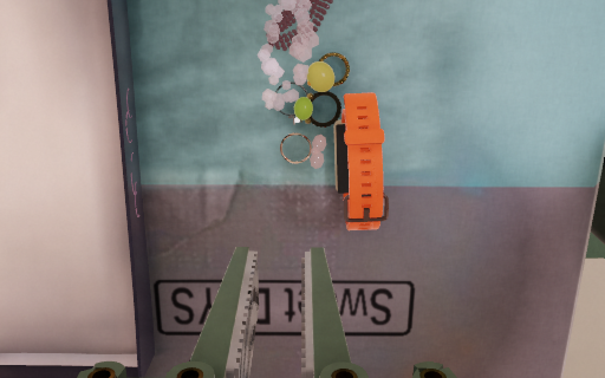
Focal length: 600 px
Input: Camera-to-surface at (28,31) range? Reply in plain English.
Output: The surface at (28,31) sits about 32.2 cm away.
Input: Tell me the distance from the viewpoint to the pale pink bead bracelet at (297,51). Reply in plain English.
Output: Depth: 31.6 cm.
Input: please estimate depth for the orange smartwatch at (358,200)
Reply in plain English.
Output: Roughly 29.3 cm.
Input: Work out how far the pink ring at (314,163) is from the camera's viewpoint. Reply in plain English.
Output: Roughly 34.5 cm from the viewpoint.
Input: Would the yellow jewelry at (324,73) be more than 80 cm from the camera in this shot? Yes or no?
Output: no
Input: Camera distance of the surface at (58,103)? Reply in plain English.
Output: Somewhere near 33.6 cm.
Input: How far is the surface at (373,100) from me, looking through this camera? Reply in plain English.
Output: 30.0 cm from the camera.
